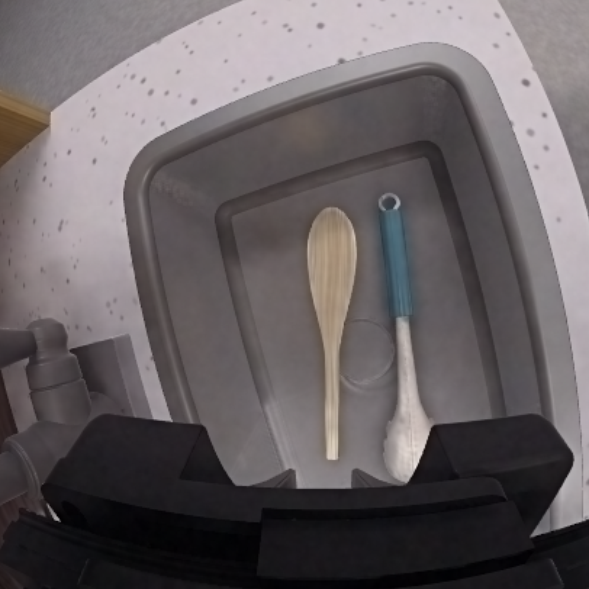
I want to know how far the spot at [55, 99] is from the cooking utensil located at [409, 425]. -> 1459 mm
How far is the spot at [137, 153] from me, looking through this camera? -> 178 mm
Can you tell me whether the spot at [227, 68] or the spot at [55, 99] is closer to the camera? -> the spot at [227, 68]
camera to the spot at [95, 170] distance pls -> 187 mm
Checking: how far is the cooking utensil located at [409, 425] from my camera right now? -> 190 mm
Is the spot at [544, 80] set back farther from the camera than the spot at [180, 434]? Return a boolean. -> true
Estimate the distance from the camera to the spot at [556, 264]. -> 123 mm
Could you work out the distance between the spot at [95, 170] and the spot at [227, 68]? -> 95 mm
